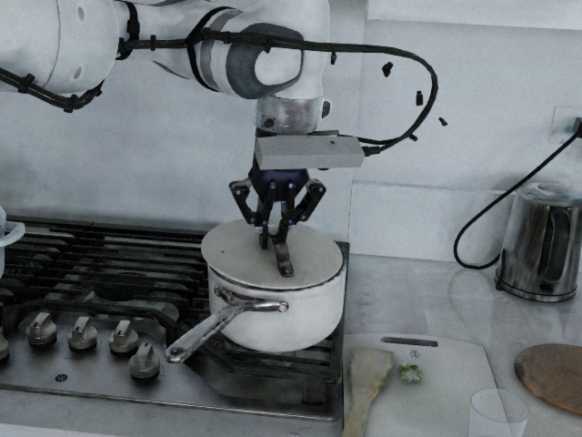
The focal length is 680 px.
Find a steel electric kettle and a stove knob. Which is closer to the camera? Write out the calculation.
Steel electric kettle: pixel (557, 238), depth ≈ 113.6 cm
Stove knob: pixel (82, 330), depth ≈ 96.9 cm
Compare the depths: 96.9 < 113.6
Closer to the camera: stove knob
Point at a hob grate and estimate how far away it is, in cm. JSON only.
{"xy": [36, 301], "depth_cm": 105.4}
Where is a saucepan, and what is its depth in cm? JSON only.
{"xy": [291, 326], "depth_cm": 90.4}
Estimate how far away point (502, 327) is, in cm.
114.0
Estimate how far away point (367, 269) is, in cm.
133.6
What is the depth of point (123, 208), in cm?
142.1
